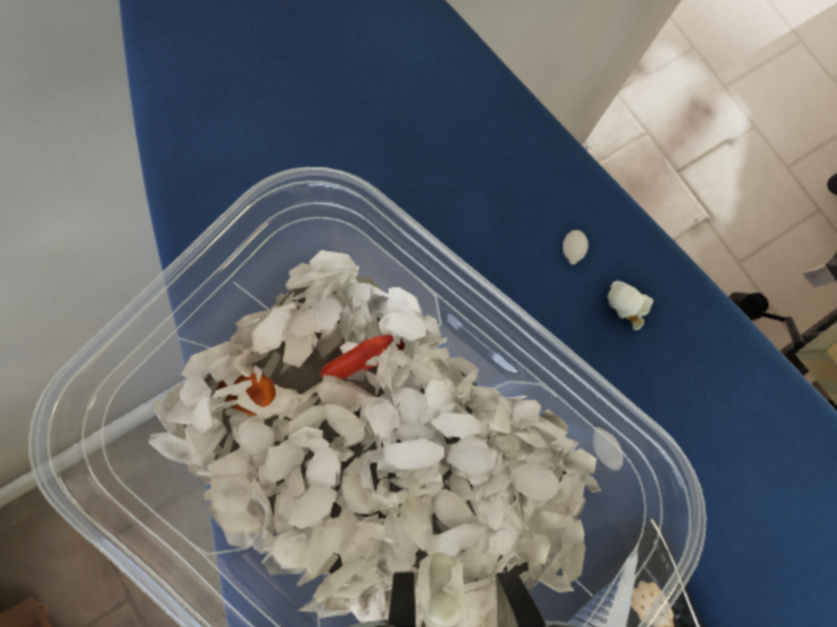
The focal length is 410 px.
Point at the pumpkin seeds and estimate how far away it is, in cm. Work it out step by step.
Position in the image: (497, 543)
Endpoints: (302, 568), (473, 364)
Apparent span = √((473 − 302)² + (568 − 364)²) = 266 px
Real span ≈ 9.5 cm
Distance from the camera = focal length × real span / apparent span = 410 × 9.5 / 266 = 14.6 cm
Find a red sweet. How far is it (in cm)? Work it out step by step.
Position in the image: (352, 357)
Endpoints: (333, 375), (394, 338)
Apparent span = √((394 − 333)² + (375 − 338)²) = 71 px
Real span ≈ 2.8 cm
Distance from the camera = focal length × real span / apparent span = 410 × 2.8 / 71 = 16.2 cm
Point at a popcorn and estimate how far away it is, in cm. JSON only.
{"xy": [627, 303], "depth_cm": 19.3}
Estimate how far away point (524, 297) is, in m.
0.205
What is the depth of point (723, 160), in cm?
121.5
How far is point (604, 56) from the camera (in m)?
0.744
